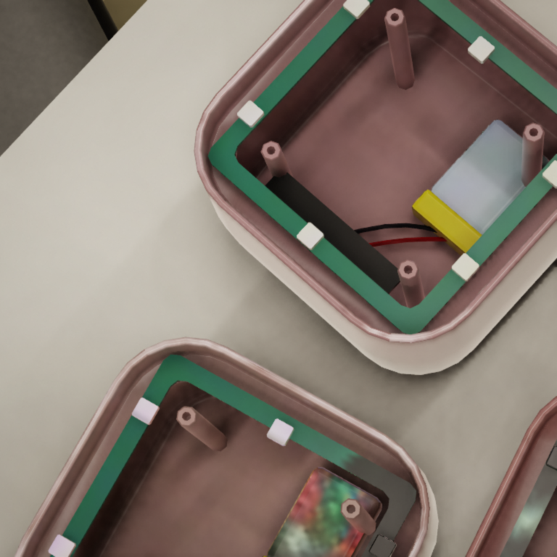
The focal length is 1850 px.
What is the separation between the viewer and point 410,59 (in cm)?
48.5

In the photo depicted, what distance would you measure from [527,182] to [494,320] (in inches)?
1.56

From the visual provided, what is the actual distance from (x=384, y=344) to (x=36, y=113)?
698 mm

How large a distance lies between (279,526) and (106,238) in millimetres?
93

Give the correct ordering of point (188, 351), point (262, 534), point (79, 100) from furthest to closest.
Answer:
point (79, 100)
point (262, 534)
point (188, 351)

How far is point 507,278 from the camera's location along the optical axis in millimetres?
438

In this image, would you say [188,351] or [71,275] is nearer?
[188,351]

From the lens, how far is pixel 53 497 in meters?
0.436

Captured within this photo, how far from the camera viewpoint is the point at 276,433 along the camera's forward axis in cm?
43.7

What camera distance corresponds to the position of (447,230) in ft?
1.596

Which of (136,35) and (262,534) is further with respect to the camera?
(136,35)

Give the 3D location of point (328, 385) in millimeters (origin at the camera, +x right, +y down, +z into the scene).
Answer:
(13, 28, 491)

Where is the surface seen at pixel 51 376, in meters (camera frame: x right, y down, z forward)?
(-0.062, 0.026, 0.501)

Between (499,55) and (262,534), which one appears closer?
(499,55)

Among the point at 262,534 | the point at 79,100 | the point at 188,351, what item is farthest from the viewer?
the point at 79,100

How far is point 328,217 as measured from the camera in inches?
18.23

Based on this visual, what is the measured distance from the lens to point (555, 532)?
474 mm

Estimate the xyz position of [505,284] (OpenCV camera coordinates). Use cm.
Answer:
(5.4, 0.1, 44.2)

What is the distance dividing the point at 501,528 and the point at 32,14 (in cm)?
75.2

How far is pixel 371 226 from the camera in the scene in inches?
19.40

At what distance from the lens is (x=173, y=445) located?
0.491 meters

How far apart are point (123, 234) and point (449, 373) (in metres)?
0.097

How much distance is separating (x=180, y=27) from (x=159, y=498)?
0.132 metres
